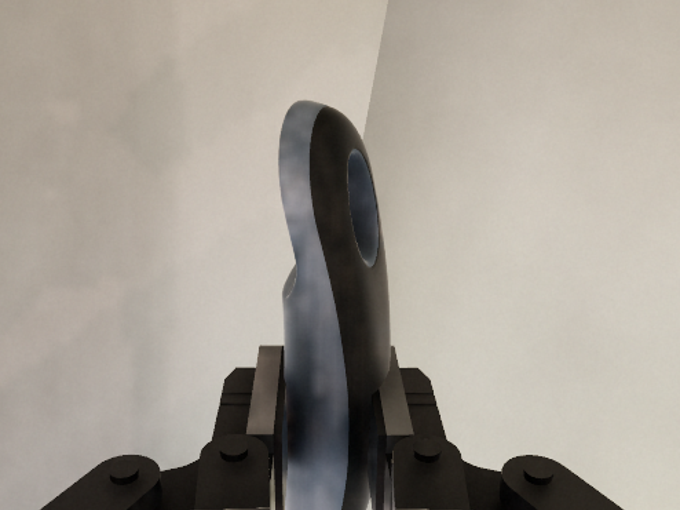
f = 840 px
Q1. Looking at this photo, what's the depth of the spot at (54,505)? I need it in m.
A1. Roughly 0.13 meters.

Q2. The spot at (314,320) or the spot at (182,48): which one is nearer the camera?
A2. The spot at (314,320).

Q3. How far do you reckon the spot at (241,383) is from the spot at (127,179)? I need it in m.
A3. Roughly 0.05 meters.

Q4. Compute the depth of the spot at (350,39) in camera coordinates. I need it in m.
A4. Roughly 0.29 meters.

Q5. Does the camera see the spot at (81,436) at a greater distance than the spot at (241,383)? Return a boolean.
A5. True

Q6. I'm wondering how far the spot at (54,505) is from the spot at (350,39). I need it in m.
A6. Roughly 0.20 meters.

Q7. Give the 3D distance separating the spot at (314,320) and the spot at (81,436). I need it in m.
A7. Roughly 0.09 meters.

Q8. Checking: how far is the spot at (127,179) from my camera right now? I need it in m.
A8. Roughly 0.18 meters.

